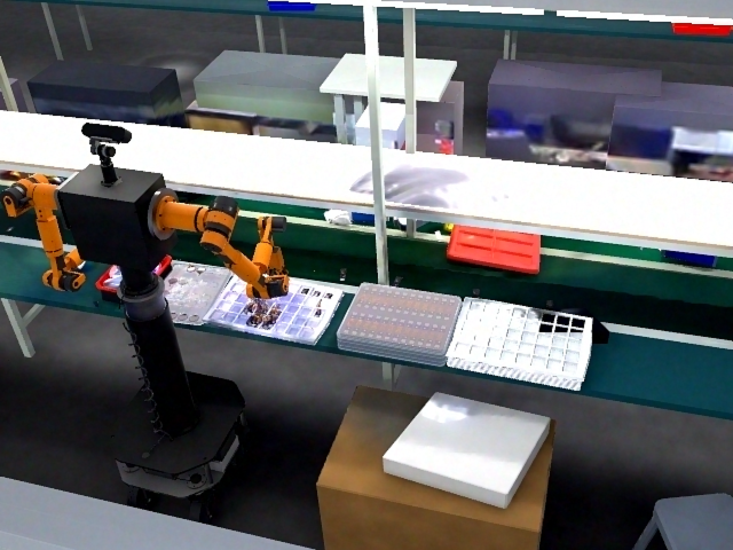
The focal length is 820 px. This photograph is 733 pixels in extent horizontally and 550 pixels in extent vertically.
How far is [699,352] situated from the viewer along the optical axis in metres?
2.950

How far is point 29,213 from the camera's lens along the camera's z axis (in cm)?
393.2

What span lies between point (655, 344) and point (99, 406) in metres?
2.541

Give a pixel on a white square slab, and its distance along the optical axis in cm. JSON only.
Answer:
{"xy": [451, 445], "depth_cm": 284.5}

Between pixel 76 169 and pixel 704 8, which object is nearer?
pixel 704 8

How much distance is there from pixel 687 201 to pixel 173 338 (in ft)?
6.346

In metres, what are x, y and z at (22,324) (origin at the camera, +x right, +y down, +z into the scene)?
(-1.728, 0.250, 4.121)

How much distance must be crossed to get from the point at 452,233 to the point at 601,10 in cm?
140.5

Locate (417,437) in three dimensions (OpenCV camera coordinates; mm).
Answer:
(179, 569, 2882)

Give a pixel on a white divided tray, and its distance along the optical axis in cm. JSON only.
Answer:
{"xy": [293, 309], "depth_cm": 324.7}

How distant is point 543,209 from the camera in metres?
2.975

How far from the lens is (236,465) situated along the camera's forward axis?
3598 mm

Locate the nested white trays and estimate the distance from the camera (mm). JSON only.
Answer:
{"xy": [510, 354], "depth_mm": 2912}

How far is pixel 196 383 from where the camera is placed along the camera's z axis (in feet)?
11.310

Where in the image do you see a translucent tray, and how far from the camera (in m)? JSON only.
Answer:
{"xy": [365, 311], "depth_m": 3.097}

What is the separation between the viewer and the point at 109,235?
2639mm

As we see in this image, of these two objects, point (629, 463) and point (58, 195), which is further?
point (629, 463)

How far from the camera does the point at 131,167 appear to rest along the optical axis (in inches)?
132.42

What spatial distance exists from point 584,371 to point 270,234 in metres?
1.220

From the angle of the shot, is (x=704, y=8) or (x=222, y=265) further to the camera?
(x=222, y=265)

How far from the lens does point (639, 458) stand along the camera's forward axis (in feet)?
11.548
